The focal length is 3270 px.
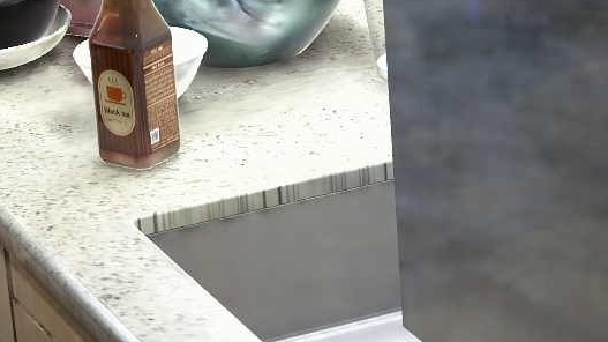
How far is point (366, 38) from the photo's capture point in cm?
328.7

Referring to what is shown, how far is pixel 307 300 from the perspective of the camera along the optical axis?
2.981 m

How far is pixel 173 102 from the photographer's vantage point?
299.4 centimetres

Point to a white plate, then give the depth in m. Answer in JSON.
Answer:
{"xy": [60, 20], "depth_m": 3.329}

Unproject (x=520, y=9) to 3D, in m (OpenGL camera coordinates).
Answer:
(0.106, 0.079, -1.592)

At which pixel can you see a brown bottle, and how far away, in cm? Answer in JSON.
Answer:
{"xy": [130, 112], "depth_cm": 296.3}

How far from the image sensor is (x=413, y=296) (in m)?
1.792

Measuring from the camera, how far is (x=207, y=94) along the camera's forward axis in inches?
124.65

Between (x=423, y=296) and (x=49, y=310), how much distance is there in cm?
117.9

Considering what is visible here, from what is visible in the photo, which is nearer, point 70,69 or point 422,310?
point 422,310

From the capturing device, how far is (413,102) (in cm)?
173.6

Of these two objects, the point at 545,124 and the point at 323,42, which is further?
the point at 323,42

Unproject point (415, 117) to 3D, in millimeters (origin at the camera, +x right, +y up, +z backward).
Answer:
(60, 29, -1738)

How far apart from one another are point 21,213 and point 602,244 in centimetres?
140.2

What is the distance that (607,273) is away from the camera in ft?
5.135

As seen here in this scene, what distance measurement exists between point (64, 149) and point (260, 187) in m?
0.225

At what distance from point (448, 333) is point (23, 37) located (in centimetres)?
155.0

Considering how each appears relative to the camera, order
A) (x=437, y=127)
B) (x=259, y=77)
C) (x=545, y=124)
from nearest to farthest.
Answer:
(x=545, y=124) → (x=437, y=127) → (x=259, y=77)

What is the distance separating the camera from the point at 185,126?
121.52 inches
